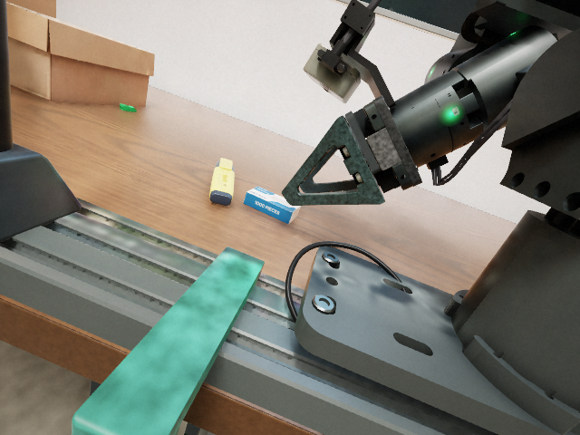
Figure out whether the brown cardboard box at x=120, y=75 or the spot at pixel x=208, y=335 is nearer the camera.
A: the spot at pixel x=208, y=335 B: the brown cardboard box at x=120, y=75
A: the spot at pixel x=208, y=335
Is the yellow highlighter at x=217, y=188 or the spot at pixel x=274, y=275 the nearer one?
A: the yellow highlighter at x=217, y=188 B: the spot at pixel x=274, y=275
B: the spot at pixel x=274, y=275
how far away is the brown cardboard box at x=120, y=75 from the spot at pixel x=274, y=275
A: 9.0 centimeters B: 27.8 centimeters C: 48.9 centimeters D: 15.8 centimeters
C: 48.9 centimeters
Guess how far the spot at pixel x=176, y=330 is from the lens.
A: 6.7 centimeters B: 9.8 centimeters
B: 9.8 centimeters
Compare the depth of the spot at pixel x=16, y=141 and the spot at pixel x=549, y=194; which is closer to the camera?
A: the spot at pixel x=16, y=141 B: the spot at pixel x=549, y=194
B: the spot at pixel x=549, y=194
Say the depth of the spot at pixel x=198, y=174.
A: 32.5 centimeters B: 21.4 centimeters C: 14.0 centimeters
A: 32.5 centimeters
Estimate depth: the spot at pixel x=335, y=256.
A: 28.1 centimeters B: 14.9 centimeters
B: 14.9 centimeters
